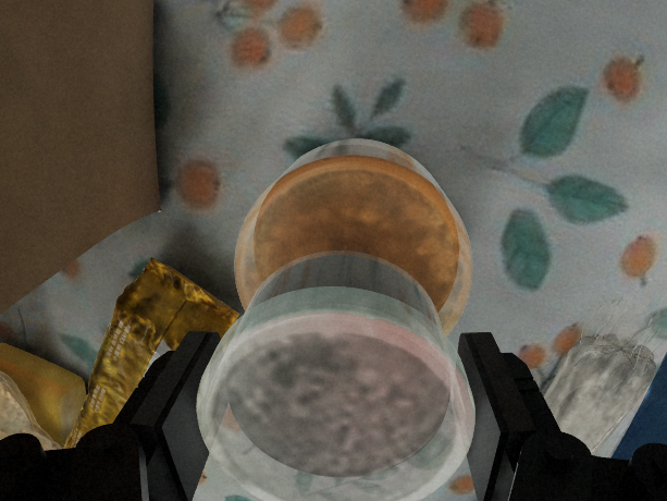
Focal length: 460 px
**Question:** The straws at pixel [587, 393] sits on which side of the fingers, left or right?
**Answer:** right

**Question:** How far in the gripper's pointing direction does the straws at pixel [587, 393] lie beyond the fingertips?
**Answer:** 77 mm

